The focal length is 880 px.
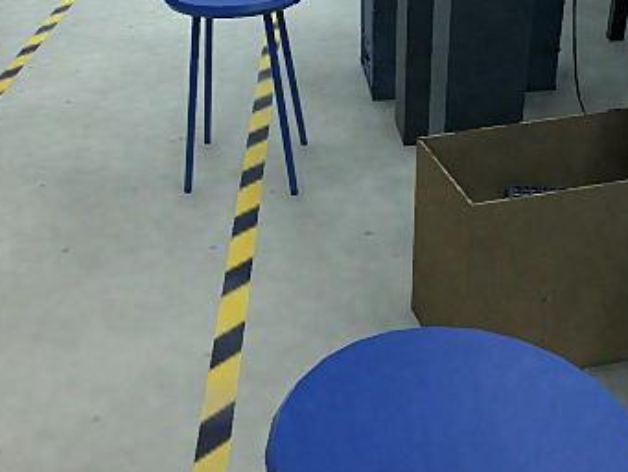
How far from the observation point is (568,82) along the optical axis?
2.41m

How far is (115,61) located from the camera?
264.1 centimetres

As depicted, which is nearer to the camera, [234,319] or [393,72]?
[234,319]

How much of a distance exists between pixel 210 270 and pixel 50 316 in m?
0.32

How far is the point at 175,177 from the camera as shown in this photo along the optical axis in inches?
79.64

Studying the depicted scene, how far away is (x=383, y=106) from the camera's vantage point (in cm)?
231.5

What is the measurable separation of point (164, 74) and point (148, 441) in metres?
1.44

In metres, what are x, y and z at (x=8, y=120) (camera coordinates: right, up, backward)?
(-0.824, 0.309, -2.309)

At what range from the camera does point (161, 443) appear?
4.405 ft

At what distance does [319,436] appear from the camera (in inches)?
29.66

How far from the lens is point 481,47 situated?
5.045 ft

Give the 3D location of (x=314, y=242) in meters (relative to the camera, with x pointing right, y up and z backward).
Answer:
(-0.002, -0.012, -1.788)

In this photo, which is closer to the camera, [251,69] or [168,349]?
[168,349]

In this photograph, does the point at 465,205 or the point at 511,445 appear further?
the point at 465,205

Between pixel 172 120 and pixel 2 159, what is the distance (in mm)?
442

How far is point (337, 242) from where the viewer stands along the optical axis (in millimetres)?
1786

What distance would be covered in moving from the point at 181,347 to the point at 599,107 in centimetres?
130.4

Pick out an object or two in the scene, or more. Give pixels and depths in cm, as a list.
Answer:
- cardboard box [627, 172]: 155.4 cm
